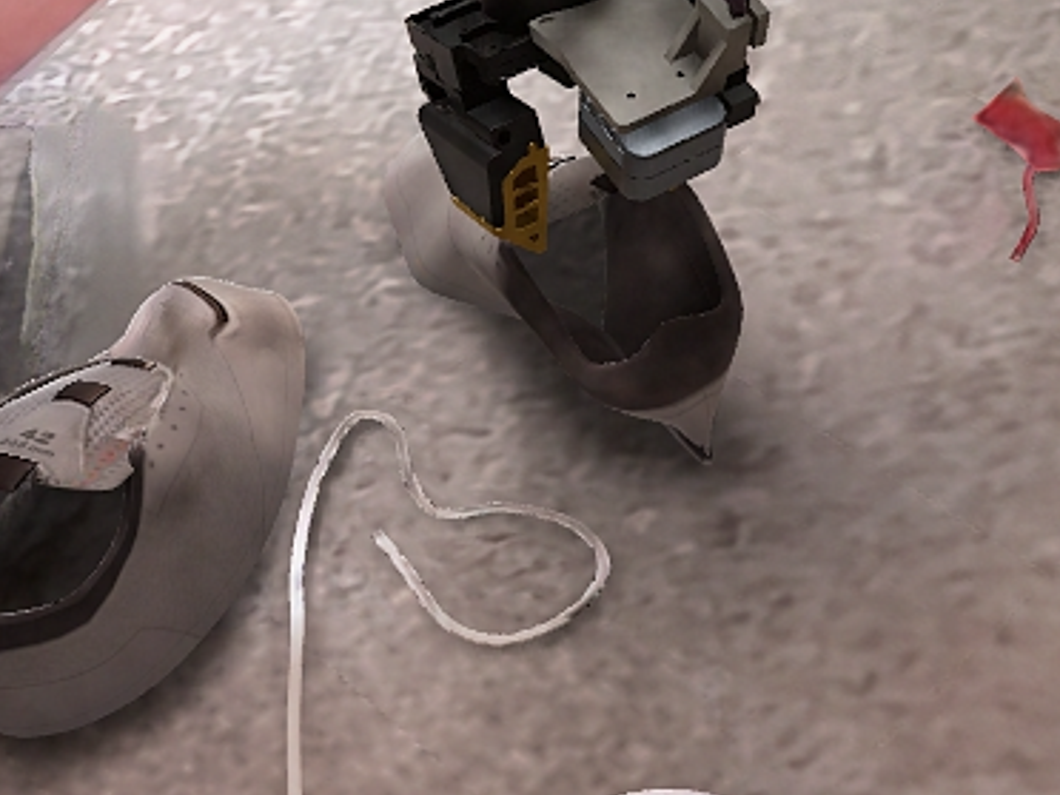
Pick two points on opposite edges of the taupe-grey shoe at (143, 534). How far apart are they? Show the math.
True span ≈ 12.7 cm
Endpoints: (50, 373), (203, 637)
Apparent span = √((203 − 50)² + (637 − 373)²) = 305 px
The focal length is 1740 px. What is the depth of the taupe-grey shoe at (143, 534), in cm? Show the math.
Depth = focal length × true span / apparent span = 1740 × 12.7 / 305 = 72.5 cm
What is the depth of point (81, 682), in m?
0.67
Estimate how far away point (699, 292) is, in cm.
75.1
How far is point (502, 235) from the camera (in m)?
0.68
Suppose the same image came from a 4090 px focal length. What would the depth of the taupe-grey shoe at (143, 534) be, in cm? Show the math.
Depth = focal length × true span / apparent span = 4090 × 12.7 / 305 = 170.3 cm
